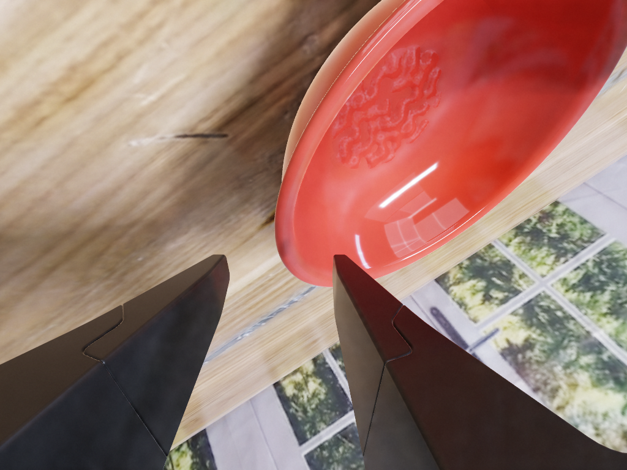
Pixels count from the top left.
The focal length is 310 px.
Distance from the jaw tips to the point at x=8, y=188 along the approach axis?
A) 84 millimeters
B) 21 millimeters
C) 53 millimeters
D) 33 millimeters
B
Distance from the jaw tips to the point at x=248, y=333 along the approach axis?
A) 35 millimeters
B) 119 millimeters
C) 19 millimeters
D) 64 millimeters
B
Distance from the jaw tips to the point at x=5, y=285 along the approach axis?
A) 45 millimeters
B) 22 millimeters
B
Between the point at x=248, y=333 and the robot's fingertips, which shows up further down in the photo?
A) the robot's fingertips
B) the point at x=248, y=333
B
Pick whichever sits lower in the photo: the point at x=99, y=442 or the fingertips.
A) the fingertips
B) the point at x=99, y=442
B
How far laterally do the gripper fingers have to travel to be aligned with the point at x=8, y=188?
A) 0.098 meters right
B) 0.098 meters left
B
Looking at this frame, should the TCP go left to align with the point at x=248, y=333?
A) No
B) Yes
B
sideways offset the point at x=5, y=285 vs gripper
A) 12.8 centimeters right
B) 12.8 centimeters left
B
